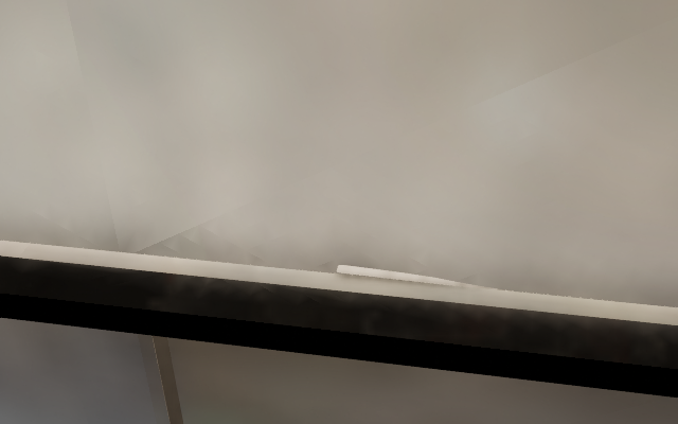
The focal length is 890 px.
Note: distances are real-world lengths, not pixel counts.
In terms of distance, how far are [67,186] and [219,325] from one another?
0.263 meters

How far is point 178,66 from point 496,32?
341mm

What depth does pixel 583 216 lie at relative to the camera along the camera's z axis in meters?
0.955

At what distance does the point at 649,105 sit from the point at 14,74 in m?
0.691

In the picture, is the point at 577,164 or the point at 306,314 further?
the point at 306,314

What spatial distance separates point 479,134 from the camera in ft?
3.046

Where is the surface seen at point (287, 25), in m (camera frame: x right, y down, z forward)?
(-0.052, -0.190, 0.908)

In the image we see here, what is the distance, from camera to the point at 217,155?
1.014m

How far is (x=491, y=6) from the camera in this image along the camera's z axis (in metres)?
0.852

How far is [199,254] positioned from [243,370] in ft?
0.625

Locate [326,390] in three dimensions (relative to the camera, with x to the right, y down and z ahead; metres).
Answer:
(-0.016, 0.237, 1.182)

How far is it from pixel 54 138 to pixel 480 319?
0.538 m

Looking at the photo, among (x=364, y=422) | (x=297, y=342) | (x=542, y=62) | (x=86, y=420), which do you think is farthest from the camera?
(x=86, y=420)

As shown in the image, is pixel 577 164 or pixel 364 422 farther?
pixel 364 422

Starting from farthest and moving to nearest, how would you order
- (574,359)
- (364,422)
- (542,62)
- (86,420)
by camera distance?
(86,420) > (364,422) > (574,359) > (542,62)

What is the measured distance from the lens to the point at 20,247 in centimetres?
114.4

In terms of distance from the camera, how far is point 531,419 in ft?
3.711

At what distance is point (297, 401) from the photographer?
3.954ft

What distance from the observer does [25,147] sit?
106.8 cm

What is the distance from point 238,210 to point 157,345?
0.270m

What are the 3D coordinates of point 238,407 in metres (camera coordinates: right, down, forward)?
(-0.139, 0.272, 1.237)

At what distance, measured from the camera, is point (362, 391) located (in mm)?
1169

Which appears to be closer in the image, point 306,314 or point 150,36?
point 150,36
